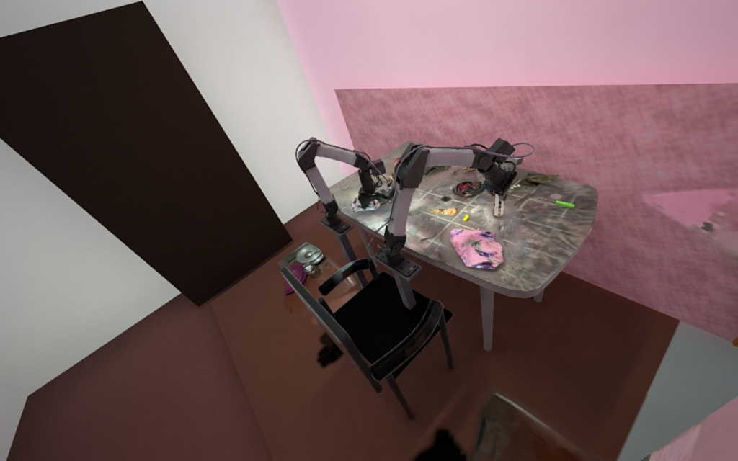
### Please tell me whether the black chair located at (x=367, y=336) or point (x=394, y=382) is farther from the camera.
the black chair located at (x=367, y=336)

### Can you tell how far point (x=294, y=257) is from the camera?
approx. 2.45 m

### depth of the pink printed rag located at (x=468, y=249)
approx. 1.02 m

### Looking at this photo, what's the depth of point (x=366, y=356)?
approx. 1.18 m

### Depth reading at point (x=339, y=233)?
approx. 1.35 m

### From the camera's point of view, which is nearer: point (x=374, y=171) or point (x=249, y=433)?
point (x=374, y=171)

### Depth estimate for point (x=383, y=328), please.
approx. 1.27 m

